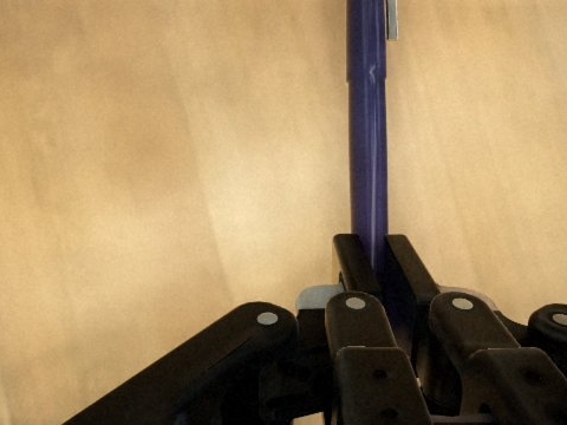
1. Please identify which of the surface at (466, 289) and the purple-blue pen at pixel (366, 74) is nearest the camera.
the surface at (466, 289)
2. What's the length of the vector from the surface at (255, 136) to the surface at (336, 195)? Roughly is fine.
around 3 cm
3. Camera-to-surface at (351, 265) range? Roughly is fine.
around 14 cm
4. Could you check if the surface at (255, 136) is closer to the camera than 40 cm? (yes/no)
yes
